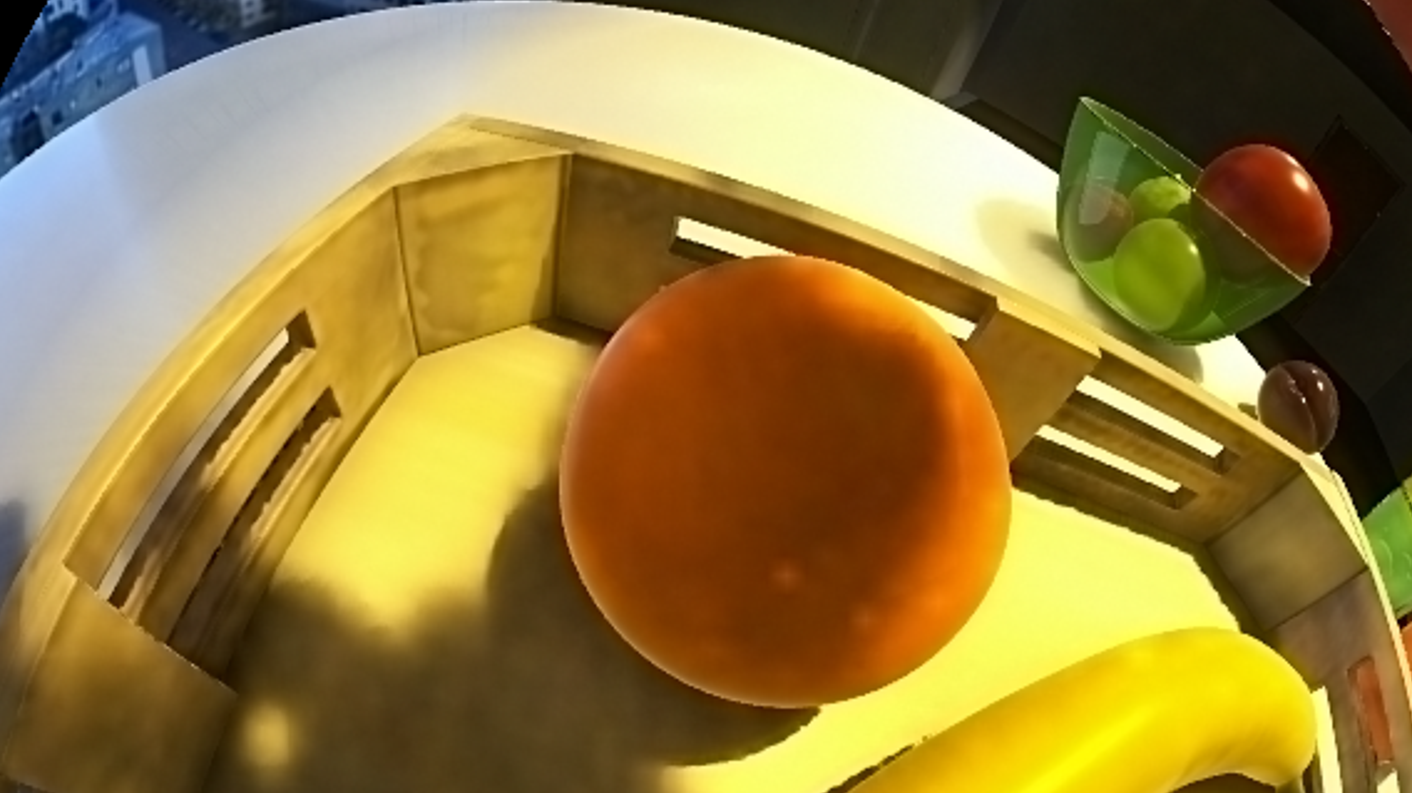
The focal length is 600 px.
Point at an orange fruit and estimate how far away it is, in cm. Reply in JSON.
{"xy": [784, 545], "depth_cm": 6.2}
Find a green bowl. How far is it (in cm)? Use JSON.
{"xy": [1179, 284], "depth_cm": 21.6}
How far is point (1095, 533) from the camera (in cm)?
16.3
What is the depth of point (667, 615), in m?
0.067
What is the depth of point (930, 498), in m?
0.065
